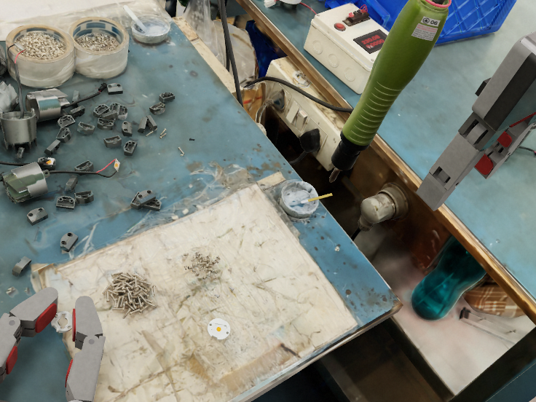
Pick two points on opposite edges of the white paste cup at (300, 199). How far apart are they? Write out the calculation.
Physical span ≈ 6.1 cm
Opposite edges: (300, 181), (300, 219)
Span in the image = 219 − 181 = 38 px
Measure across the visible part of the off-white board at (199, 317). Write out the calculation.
Physical span ≈ 26.9 cm
Opposite edges: (142, 220), (243, 392)
Span in the image = √((243 − 142)² + (392 − 220)²) = 199 px
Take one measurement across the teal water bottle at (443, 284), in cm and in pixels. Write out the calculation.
Physical span ≈ 7.3 cm
Opposite edges: (431, 272), (458, 298)
Span in the image = √((458 − 431)² + (298 − 272)²) = 37 px
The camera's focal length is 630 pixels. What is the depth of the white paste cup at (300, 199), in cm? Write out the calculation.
Depth = focal length × physical span / span in the image = 630 × 6.1 / 38 = 101.1 cm
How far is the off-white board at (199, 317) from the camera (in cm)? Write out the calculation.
Depth = focal length × physical span / span in the image = 630 × 26.9 / 199 = 85.2 cm
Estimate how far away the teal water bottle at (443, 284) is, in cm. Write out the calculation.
Depth = focal length × physical span / span in the image = 630 × 7.3 / 37 = 124.3 cm
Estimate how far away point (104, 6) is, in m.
1.133
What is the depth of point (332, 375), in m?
1.545
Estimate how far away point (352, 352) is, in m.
1.602
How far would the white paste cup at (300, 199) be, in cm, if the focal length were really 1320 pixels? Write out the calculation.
Depth = focal length × physical span / span in the image = 1320 × 6.1 / 38 = 211.9 cm
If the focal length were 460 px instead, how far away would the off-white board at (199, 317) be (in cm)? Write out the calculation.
Depth = focal length × physical span / span in the image = 460 × 26.9 / 199 = 62.2 cm
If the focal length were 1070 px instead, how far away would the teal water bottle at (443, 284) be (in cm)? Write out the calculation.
Depth = focal length × physical span / span in the image = 1070 × 7.3 / 37 = 211.1 cm
